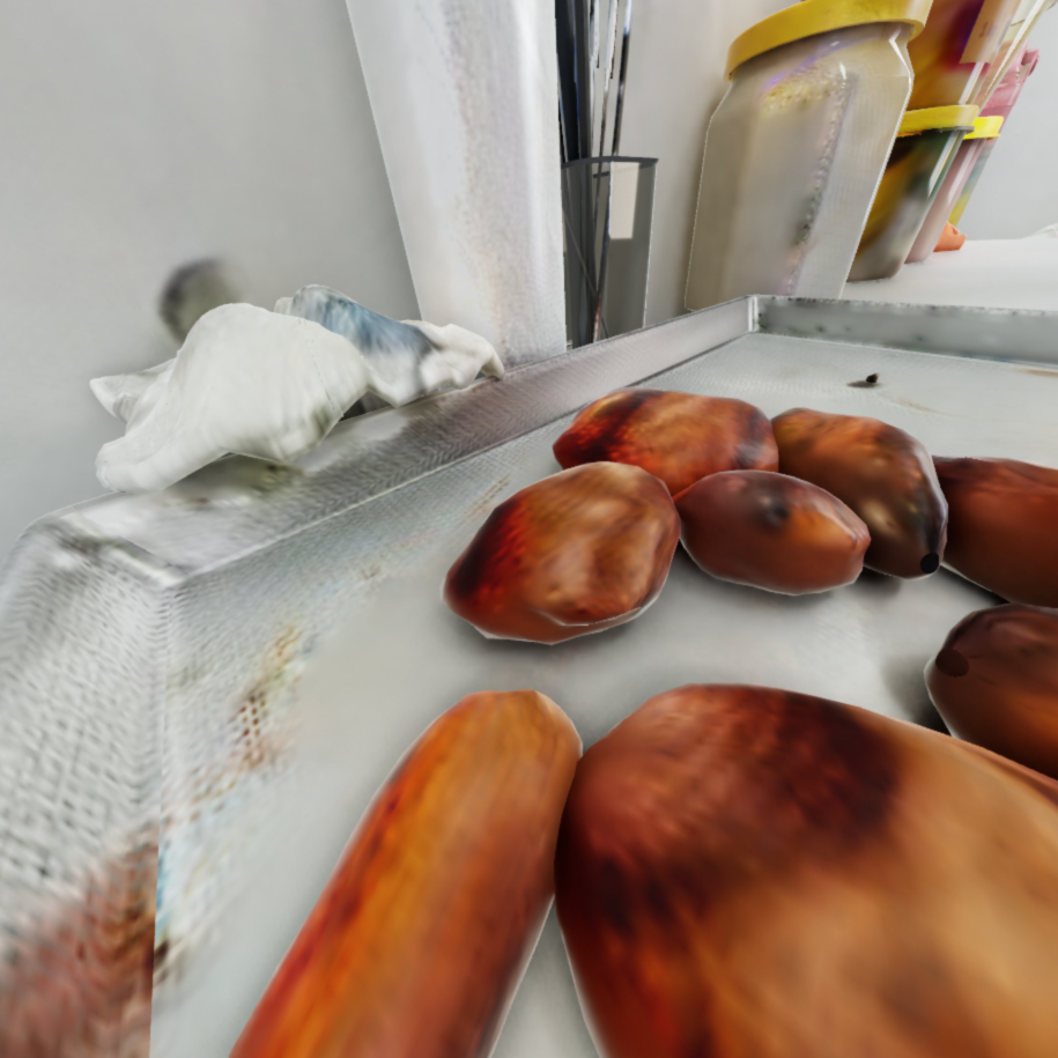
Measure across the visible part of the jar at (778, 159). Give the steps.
Actual size: about 13.2 cm
Endpoints: (706, 134), (876, 193)
Apparent size = sqrt((876 - 706)^2 + (193 - 134)^2) = 180 px
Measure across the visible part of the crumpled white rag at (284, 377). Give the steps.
Actual size: about 12.9 cm
Endpoints: (115, 416), (475, 334)
Apparent size = sqrt((475 - 115)^2 + (416 - 334)^2) = 369 px
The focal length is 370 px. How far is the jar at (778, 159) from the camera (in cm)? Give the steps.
Depth = focal length * actual size / apparent size = 370 * 13.2 / 180 = 27.1 cm
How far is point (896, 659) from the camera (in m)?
0.072
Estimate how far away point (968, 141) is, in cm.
40.8
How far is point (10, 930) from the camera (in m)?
0.044
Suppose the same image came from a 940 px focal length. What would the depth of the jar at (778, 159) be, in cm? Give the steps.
Depth = focal length * actual size / apparent size = 940 * 13.2 / 180 = 68.9 cm
